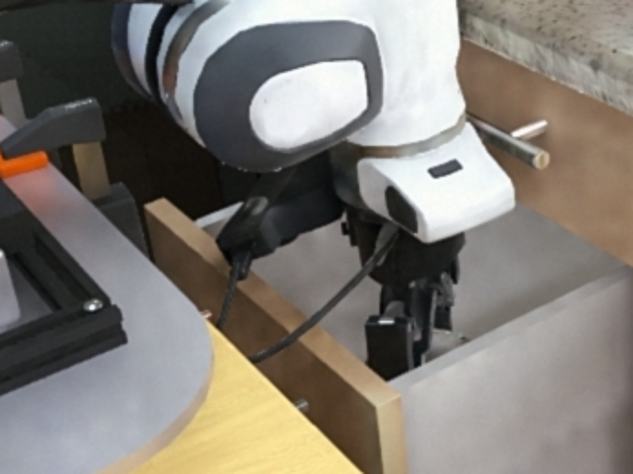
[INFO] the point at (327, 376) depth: 80.4cm.
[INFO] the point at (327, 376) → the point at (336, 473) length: 23.6cm.
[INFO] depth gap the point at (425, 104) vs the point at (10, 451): 18.0cm.
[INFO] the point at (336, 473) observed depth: 56.8cm.
